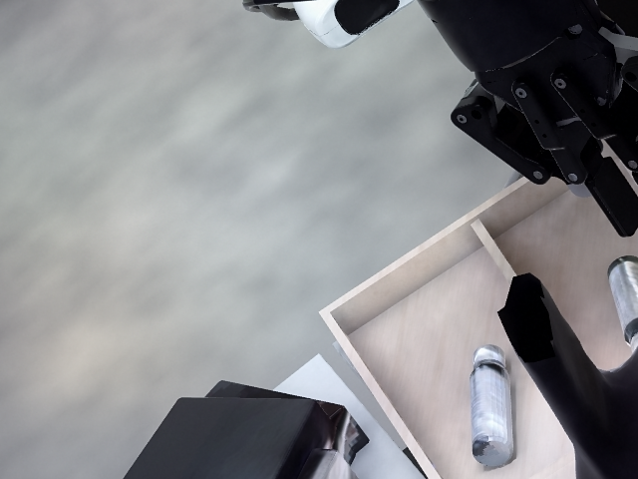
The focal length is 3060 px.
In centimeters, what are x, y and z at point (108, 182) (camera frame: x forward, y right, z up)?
(344.5, -23.7, 6.4)

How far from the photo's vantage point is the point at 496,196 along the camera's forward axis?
1.761 meters

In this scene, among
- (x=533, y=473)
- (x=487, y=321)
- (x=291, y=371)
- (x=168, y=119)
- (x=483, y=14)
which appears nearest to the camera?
(x=483, y=14)

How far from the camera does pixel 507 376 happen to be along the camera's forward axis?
5.412ft

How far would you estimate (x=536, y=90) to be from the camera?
149.8cm

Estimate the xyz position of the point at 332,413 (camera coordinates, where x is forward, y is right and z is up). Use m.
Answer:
(1.706, 0.007, -0.097)

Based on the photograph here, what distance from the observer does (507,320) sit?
93.7 cm

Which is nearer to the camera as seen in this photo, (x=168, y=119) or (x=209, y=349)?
(x=209, y=349)

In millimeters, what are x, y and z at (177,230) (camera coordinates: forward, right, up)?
(3307, -152, 10)

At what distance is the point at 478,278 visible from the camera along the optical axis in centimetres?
174.9

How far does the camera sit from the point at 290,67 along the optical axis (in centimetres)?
341.8

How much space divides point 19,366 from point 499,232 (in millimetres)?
1578

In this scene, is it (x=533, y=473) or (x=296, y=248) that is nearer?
(x=533, y=473)

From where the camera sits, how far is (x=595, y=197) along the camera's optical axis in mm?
1532

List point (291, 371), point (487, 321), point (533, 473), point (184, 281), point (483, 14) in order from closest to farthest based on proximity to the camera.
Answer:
point (483, 14) < point (533, 473) < point (487, 321) < point (291, 371) < point (184, 281)

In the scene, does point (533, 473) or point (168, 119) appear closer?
point (533, 473)

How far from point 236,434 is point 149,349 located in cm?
147.9

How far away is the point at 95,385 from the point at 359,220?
1.068 feet

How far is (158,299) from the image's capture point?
3235 millimetres

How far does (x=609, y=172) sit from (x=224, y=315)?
1.639m

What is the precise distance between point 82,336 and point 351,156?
34.5 centimetres

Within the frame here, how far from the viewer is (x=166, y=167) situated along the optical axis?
11.171 ft

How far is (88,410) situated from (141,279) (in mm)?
183
